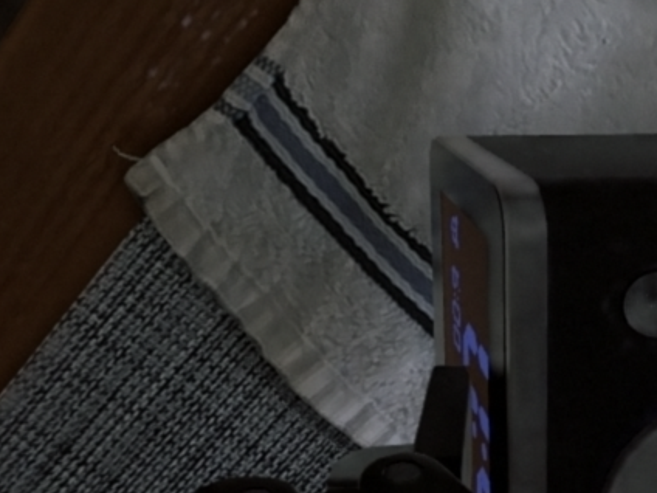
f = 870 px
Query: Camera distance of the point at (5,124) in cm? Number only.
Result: 24.8
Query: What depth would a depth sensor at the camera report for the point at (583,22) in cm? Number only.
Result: 20.5
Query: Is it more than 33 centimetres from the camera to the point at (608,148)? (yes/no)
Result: no
